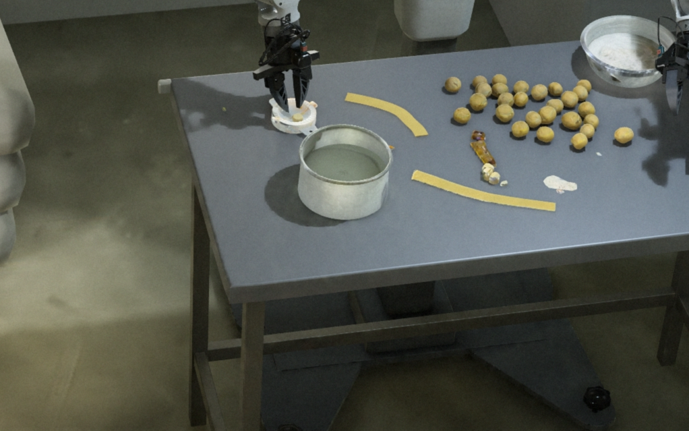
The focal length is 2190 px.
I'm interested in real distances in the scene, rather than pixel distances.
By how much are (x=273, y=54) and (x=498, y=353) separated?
4.070 ft

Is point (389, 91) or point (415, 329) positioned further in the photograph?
point (415, 329)

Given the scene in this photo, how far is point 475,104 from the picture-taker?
4444 mm

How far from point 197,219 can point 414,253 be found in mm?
709

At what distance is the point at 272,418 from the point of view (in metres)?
5.024

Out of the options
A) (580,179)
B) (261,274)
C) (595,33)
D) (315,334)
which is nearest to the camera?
(261,274)

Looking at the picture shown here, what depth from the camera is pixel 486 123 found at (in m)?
4.433

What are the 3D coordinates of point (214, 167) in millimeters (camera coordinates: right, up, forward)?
(-255, 93, 4277)

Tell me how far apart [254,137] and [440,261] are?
0.503 metres

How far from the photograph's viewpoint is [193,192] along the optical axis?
4631 millimetres

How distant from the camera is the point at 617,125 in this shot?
175.34 inches

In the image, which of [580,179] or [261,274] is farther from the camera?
[580,179]

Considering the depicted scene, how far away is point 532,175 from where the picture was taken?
14.149ft

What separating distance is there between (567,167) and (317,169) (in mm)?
512

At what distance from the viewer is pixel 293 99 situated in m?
4.425

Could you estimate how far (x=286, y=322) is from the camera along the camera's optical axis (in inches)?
207.44

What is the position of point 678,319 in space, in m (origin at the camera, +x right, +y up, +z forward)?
(0.795, -0.247, 5.213)
